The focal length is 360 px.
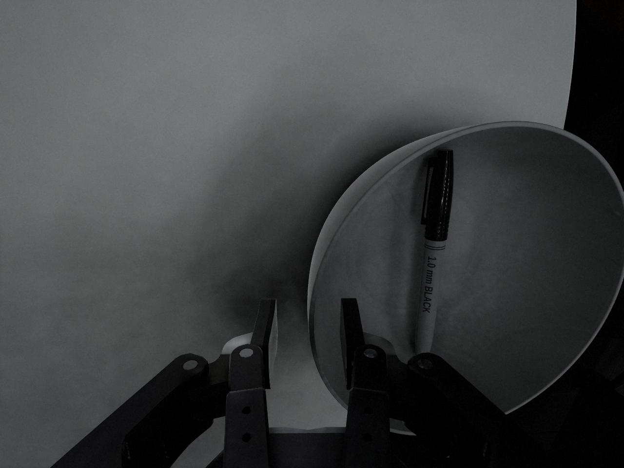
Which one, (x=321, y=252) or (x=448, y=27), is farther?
(x=448, y=27)

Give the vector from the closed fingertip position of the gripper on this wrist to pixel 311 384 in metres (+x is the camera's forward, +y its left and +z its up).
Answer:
(0.083, -0.001, -0.069)

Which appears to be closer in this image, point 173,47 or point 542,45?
point 173,47

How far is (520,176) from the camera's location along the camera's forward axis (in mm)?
209

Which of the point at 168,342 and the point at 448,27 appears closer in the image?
the point at 448,27

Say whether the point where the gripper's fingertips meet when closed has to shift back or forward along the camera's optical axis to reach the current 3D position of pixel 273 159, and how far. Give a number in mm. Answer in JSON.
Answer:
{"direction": "forward", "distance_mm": 21}

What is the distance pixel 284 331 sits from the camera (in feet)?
0.789

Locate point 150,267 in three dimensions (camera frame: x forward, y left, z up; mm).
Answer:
(206, 93, -19)

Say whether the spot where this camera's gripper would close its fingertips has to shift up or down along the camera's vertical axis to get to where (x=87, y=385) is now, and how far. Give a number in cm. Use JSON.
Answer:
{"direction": "down", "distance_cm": 5.4}

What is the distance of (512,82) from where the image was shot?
0.699ft

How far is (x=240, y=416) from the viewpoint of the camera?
10.1 cm

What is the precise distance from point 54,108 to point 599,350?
1931 mm

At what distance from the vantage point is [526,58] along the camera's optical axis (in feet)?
0.689

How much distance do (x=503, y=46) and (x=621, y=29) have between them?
1.204 metres

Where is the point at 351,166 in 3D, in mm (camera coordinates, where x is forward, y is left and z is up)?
(210, -23, 39)

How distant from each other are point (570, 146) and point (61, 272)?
0.263 meters

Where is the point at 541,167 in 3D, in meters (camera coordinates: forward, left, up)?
(0.194, -0.124, 0.036)

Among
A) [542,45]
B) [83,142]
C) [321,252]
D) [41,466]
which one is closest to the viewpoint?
[321,252]

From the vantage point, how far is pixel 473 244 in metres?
0.242

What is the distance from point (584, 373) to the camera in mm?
647

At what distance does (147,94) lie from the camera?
176mm

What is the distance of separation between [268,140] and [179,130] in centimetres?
4.6

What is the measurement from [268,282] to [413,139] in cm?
12.3

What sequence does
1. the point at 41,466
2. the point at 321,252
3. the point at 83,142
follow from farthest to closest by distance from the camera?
1. the point at 41,466
2. the point at 83,142
3. the point at 321,252

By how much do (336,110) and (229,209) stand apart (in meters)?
0.081

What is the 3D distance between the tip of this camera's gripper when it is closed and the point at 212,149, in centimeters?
10.0

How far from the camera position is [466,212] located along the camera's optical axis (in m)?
0.232
